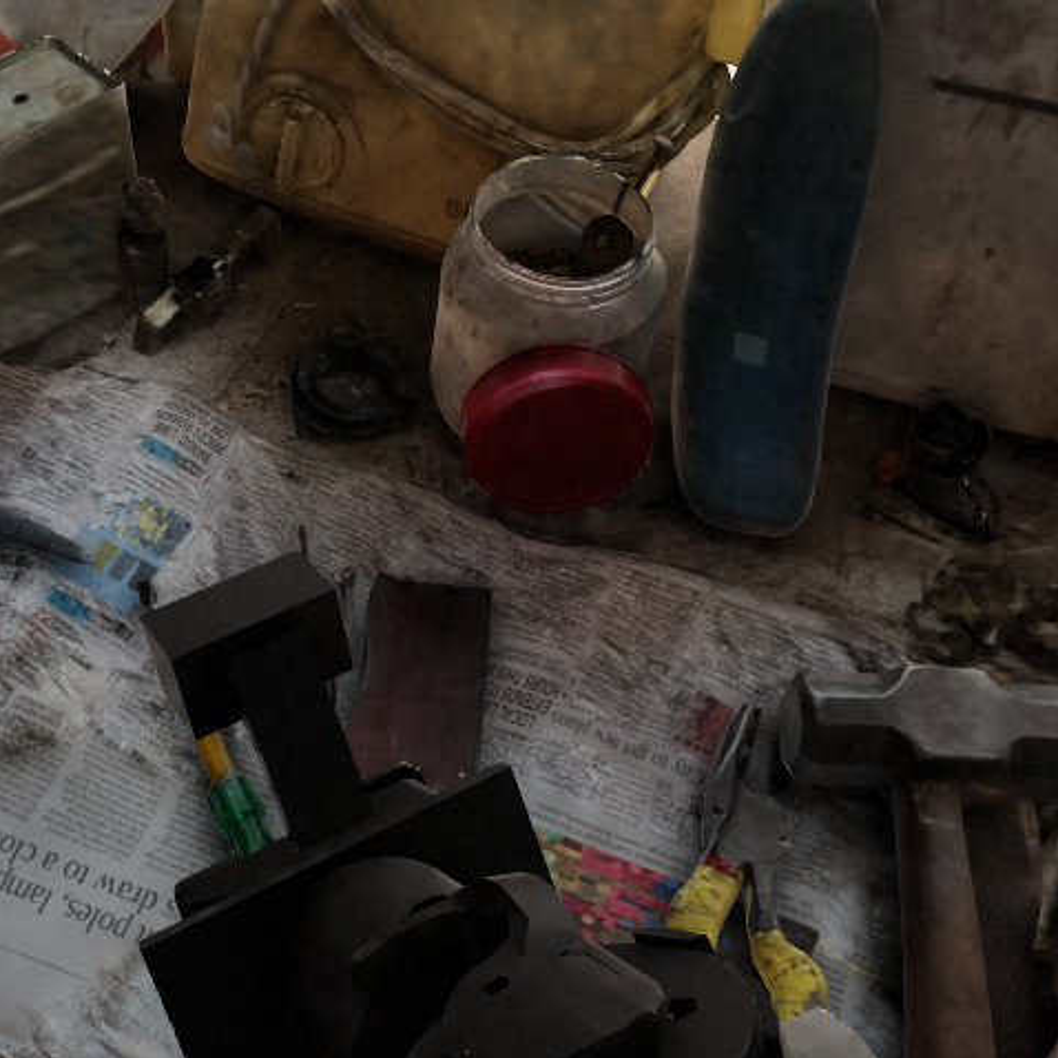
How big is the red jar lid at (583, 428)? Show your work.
Actual size ≈ 7.4 cm
Opposite edges: (460, 428), (652, 428)
Size in the image = 652 - 460 = 192 px
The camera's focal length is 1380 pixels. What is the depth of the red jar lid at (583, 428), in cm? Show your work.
Distance from the camera = focal length * actual size / size in the image = 1380 * 7.4 / 192 = 53.2 cm
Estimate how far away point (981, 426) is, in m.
0.60
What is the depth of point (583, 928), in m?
0.48
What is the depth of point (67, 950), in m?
0.47
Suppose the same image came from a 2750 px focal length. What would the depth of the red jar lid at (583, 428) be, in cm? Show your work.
Distance from the camera = focal length * actual size / size in the image = 2750 * 7.4 / 192 = 106.0 cm
